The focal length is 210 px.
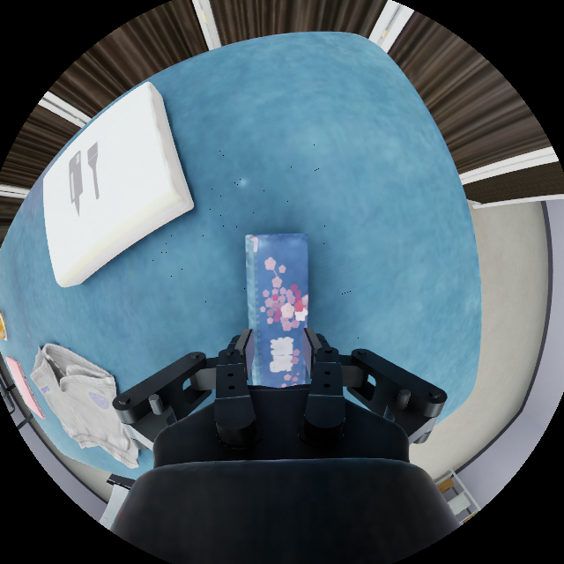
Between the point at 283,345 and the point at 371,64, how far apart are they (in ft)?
1.259

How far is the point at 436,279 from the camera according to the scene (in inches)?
8.13

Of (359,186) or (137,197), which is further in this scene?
(359,186)

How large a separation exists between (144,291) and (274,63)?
12.73 inches

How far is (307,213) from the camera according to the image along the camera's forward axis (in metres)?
0.192

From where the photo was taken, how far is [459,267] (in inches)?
8.10

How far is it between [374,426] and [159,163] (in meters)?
0.215

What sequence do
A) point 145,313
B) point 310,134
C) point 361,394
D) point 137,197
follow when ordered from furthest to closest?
point 145,313 → point 310,134 → point 137,197 → point 361,394

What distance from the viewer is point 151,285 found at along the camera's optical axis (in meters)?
0.196

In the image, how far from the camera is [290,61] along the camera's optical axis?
159mm

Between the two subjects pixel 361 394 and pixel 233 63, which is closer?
pixel 361 394

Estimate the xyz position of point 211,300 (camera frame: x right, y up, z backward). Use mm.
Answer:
(-71, -18, -201)

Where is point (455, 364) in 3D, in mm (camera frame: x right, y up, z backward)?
(271, -129, -229)

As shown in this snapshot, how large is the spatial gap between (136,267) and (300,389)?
0.704ft

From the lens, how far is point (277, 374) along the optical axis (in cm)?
17.6

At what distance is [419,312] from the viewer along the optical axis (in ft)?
0.694

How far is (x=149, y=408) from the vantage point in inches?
2.40

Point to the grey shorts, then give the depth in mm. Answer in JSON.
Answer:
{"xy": [90, 389], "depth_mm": 203}

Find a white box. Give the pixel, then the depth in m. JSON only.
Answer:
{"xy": [90, 193], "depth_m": 0.133}
